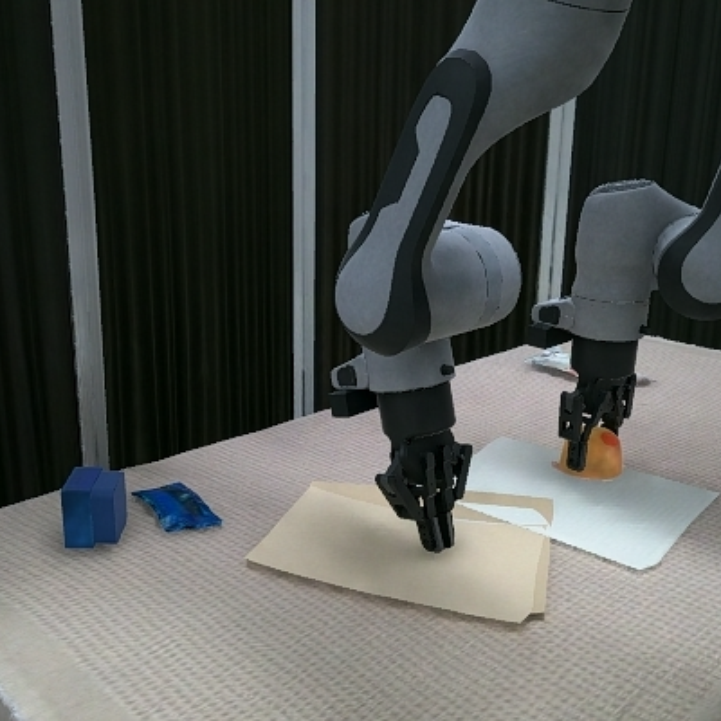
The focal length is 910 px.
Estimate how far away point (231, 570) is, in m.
0.912
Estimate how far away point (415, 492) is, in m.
0.925
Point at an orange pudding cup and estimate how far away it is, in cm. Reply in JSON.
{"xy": [597, 467], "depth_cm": 110.9}
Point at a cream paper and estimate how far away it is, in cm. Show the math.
Location: (334, 516)
Edges: (268, 534), (549, 562)
Apparent size = √((549 - 268)² + (562 - 534)²) = 282 px
True size ≈ 29.0 cm
Distance = focal length · true size / apparent size = 910 · 29.0 / 282 = 93.6 cm
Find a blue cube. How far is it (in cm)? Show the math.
Location: (103, 503)
Edges: (94, 467), (94, 546)
Apparent size = 546 - 467 = 79 px
True size ≈ 8.5 cm
Distance = focal length · true size / apparent size = 910 · 8.5 / 79 = 97.9 cm
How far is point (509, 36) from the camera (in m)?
0.673
